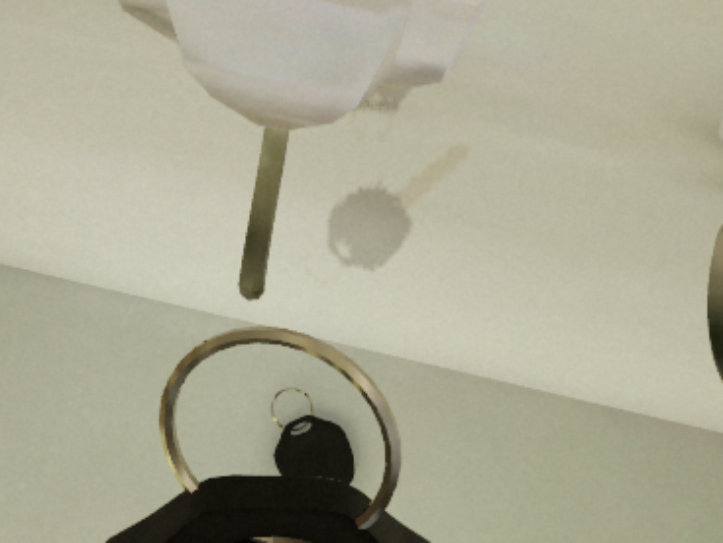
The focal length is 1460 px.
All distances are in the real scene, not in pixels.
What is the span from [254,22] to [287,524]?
0.135 ft

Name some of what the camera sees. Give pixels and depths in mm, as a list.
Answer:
- black key [323,443]: 636 mm

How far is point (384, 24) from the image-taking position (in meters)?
0.089

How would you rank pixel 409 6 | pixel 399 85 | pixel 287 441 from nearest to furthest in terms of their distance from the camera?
pixel 409 6, pixel 399 85, pixel 287 441

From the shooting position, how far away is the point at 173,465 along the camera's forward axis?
11.6cm

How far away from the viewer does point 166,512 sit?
0.384 feet

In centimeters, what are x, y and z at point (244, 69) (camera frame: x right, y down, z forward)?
(-0.8, -1.4, 10.1)

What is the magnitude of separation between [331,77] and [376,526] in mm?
37

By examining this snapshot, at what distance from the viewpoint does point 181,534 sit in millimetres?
113

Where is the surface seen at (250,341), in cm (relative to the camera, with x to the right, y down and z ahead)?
(-0.8, 0.5, 10.9)

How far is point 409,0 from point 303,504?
0.044 metres

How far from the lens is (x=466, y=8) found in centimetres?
8.6

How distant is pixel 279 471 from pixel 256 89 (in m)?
0.538

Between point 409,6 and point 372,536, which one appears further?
point 372,536

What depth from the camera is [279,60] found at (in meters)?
0.097

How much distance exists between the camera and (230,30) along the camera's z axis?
0.094 metres

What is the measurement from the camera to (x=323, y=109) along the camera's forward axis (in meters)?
0.106

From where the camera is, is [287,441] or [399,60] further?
[287,441]
